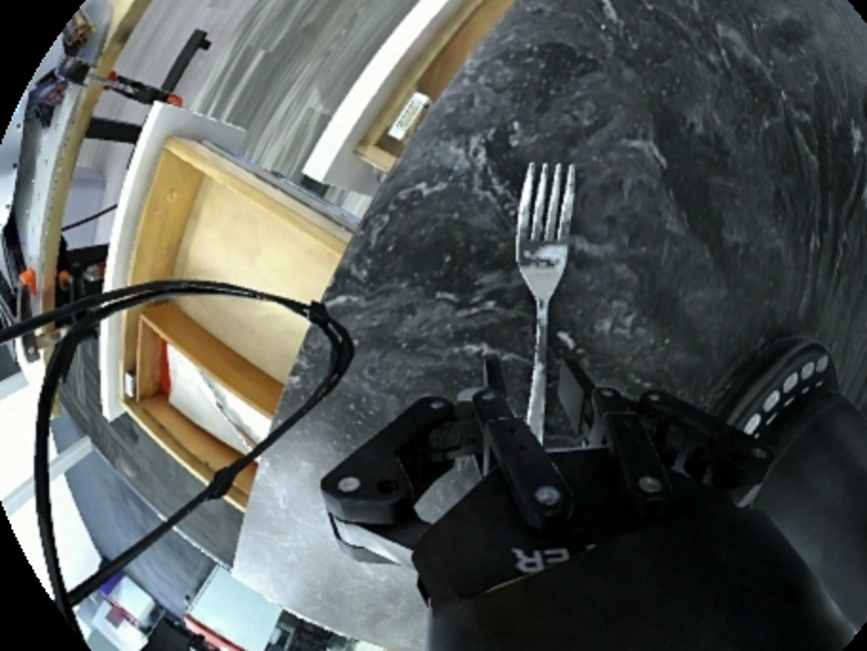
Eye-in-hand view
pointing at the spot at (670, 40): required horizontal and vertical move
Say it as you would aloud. Right by ninety-four millimetres / up by two hundred three millimetres
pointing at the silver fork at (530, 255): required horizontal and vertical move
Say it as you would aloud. Right by one millimetre / up by fifty-nine millimetres
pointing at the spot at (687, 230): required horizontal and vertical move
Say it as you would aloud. Right by ninety-seven millimetres / up by seventy-eight millimetres
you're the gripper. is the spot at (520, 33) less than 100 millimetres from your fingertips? No
